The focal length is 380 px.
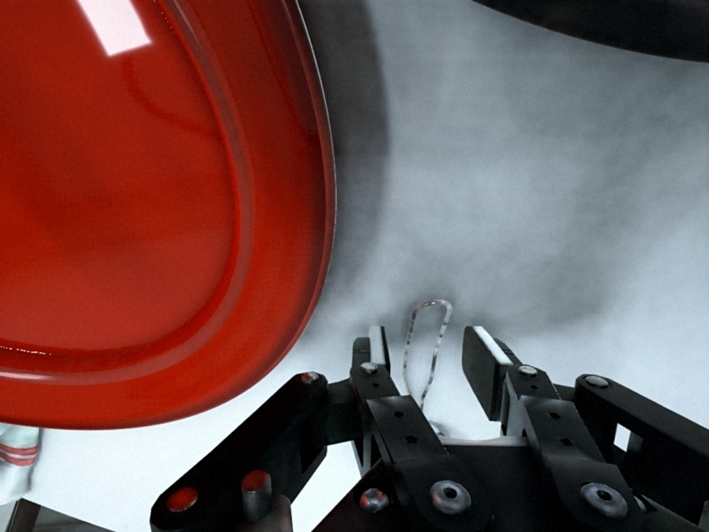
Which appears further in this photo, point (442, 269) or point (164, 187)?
point (442, 269)

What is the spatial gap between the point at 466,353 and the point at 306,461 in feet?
0.268

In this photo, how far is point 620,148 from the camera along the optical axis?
12.1 centimetres

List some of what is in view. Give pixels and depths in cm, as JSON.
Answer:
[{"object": "small steel skimmer", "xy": [404, 376], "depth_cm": 18.8}]

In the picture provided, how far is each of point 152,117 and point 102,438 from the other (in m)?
0.218

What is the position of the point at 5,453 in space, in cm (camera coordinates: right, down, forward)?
(-21.6, 11.6, 23.5)

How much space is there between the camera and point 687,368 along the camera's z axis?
184 mm

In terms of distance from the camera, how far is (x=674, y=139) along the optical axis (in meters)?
0.119

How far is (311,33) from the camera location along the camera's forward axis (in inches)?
4.10

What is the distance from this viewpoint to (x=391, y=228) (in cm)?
14.1

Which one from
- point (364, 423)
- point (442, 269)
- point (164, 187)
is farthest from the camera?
point (442, 269)

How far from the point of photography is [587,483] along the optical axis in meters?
0.067

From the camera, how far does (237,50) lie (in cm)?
8.9

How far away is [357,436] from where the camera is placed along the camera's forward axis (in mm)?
116

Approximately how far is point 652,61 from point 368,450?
0.434 feet

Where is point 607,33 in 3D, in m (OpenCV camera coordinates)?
(0.036, -0.033, 0.053)

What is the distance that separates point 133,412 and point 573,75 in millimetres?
217

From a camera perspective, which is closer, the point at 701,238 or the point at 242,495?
the point at 242,495
